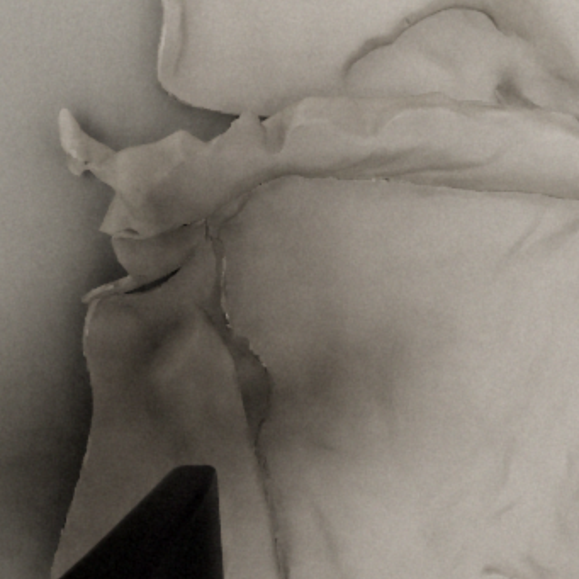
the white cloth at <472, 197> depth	299 mm
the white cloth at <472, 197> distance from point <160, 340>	111 mm
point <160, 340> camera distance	260 mm
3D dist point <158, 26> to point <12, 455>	117 mm
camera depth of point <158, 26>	243 mm
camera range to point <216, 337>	257 mm
